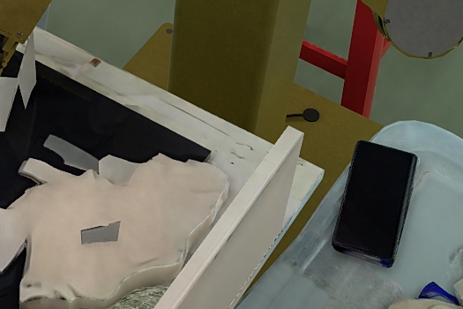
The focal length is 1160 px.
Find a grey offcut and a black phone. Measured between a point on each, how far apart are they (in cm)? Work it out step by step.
Grey offcut: pixel (60, 147), depth ≈ 118.7 cm
Black phone: pixel (384, 219), depth ≈ 130.2 cm
Difference in the image plane ≈ 36.5 cm
Depth difference = 130.2 − 118.7 = 11.5 cm
Straight-line distance = √(difference in the image plane² + depth difference²) = √(36.5² + 11.5²) = 38.3 cm
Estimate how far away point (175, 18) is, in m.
1.514
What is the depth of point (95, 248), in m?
1.093
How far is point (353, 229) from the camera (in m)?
1.291
